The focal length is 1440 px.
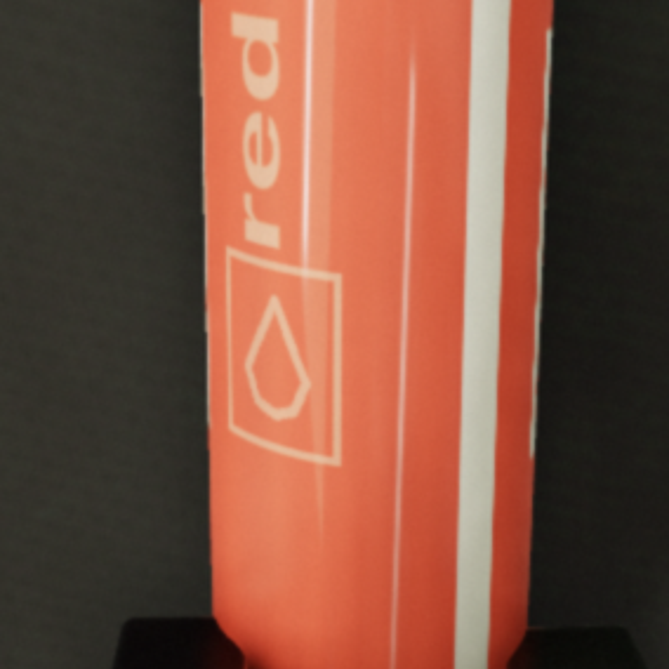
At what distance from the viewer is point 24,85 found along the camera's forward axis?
0.087 metres

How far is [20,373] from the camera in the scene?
0.093 m

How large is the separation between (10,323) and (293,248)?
0.033m

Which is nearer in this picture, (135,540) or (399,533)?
(399,533)

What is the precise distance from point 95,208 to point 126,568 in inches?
0.99

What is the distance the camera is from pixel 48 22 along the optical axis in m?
0.086

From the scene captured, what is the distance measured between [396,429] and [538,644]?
0.053ft

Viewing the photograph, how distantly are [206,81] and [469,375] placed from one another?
0.74 inches

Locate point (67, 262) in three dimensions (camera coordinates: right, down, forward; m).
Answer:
(-0.017, -0.005, 0.091)

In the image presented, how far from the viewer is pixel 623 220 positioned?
0.089 m

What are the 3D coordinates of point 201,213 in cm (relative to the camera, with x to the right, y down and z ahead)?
(-0.8, -0.8, 9.0)

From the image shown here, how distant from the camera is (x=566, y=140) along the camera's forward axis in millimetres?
88

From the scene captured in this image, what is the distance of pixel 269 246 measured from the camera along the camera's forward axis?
0.217ft

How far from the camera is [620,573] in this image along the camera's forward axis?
97mm

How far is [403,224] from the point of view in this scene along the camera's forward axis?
0.212ft

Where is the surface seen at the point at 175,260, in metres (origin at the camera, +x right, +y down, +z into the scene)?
(-0.010, -0.005, 0.091)

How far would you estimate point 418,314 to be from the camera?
0.066 metres
